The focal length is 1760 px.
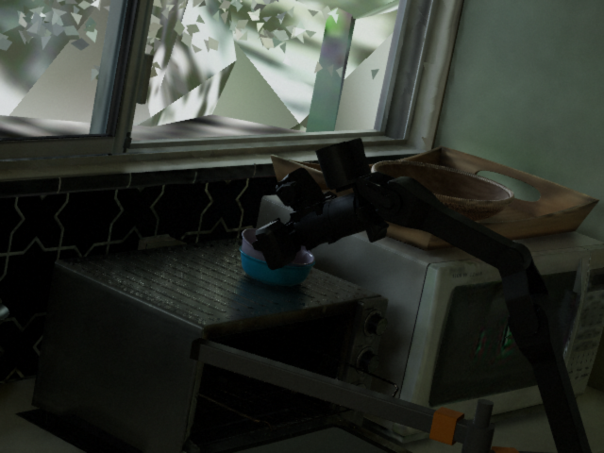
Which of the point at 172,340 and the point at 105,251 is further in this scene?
the point at 105,251

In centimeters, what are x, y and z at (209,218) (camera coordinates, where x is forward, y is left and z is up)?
(301.8, 16.0, 1.4)

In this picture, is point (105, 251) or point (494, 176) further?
point (494, 176)

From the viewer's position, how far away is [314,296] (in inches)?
103.35

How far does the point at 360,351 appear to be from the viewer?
8.806 feet

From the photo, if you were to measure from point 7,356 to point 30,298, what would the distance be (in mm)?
97

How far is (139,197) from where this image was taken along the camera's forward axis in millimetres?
2864

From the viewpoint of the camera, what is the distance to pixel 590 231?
3.289 m

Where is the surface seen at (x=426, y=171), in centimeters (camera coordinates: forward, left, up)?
(315.5, -22.3, 9.9)

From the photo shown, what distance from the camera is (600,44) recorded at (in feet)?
10.647

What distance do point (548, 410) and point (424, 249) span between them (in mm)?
479

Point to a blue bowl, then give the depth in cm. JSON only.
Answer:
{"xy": [260, 274], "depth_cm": 262.1}

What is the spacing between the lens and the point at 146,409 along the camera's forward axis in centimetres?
246.3

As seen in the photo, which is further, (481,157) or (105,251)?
(481,157)

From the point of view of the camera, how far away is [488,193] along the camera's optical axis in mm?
3106

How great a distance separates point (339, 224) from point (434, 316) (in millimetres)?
339

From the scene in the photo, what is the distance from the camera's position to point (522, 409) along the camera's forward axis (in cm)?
305.4

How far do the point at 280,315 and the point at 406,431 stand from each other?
1.312 ft
